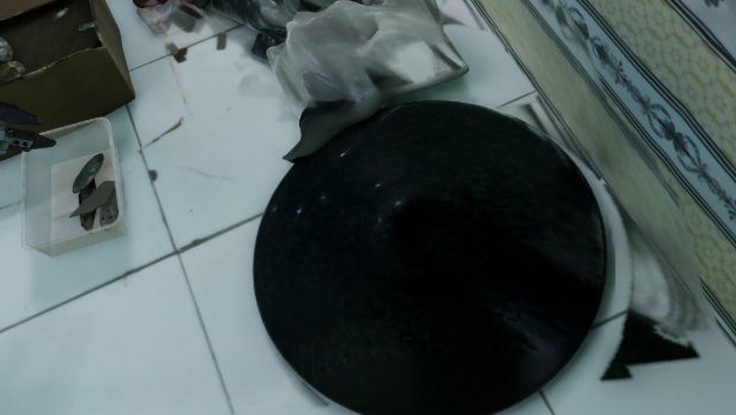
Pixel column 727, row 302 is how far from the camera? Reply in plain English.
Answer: 80.9 centimeters from the camera.
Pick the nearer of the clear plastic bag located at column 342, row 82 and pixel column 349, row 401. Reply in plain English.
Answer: Pixel column 349, row 401, it seems.
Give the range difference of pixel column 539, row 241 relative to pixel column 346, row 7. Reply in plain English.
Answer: I'd say -13.9 centimeters.
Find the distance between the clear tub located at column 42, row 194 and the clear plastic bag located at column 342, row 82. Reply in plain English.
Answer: The distance is about 43.0 centimeters.
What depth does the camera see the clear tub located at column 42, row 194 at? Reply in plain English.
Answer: Maybe 102.2 centimeters.
